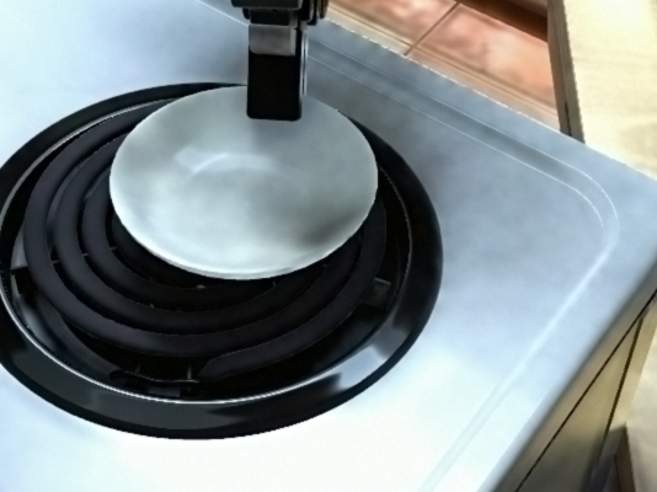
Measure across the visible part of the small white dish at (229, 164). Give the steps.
Actual span ~ 10.3 cm
Edge pixels: (109, 182), (377, 182)
Span in the image = 377 - 109 = 268 px
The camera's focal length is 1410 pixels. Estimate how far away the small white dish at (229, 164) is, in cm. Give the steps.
Distance from the camera = focal length * actual span / span in the image = 1410 * 10.3 / 268 = 54.2 cm
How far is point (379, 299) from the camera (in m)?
0.57
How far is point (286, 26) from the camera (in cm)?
55.8
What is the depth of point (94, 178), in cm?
58.1
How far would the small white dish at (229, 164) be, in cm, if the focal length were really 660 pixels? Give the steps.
Distance from the camera = focal length * actual span / span in the image = 660 * 10.3 / 268 = 25.4 cm
